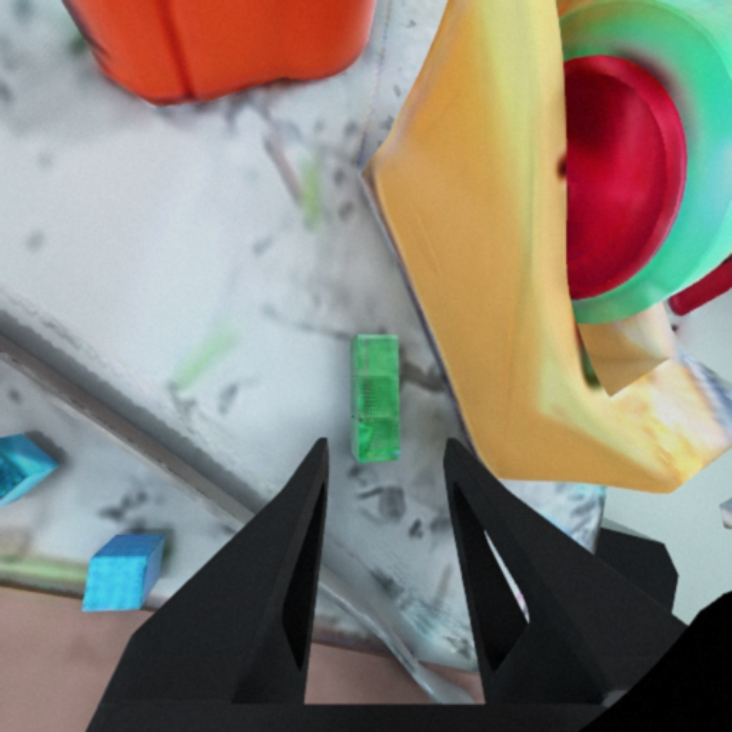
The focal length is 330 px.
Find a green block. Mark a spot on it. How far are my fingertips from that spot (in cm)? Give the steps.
Where the fingertips would meet: pixel (386, 449), depth ≈ 12.4 cm
Green block: pixel (368, 392), depth ≈ 15.5 cm
Ahead = object depth − fingertip depth = 15.5 − 12.4 = 3.1 cm
Right of the fingertips ≈ -0.7 cm
Down from the fingertips ≈ -1.9 cm
Straight-line distance = √(ahead² + right² + down²) = √(3.1² + (-0.7)² + (-1.9)²) = 3.7 cm
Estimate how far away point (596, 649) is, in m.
0.05
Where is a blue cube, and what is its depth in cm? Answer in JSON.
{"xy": [120, 584], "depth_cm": 12.9}
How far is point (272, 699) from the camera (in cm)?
6.1
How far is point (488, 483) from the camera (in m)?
0.09
